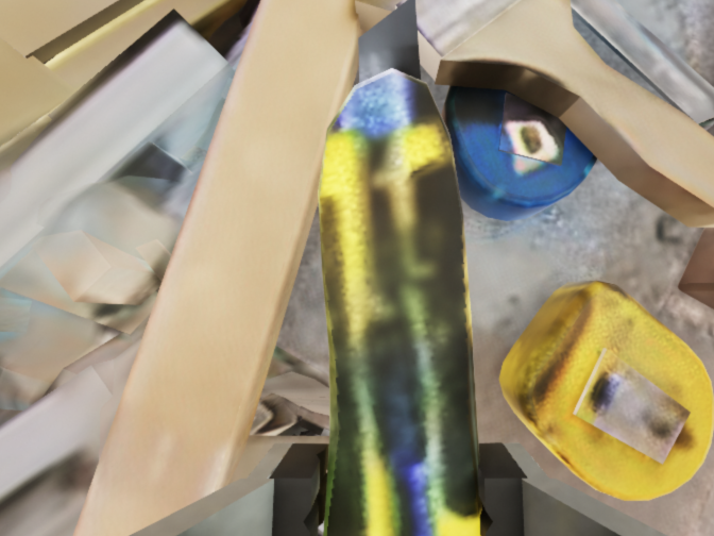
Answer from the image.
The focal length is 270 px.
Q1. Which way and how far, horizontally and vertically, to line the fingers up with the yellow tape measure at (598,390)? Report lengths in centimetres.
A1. 7.6 centimeters to the right, 1.3 centimeters up

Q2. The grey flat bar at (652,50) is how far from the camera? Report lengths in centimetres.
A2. 13.7 centimeters

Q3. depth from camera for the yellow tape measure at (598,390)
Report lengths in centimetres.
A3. 10.2 centimeters

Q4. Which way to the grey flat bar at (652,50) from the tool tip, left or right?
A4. right

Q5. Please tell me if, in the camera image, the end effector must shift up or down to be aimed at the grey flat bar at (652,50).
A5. up

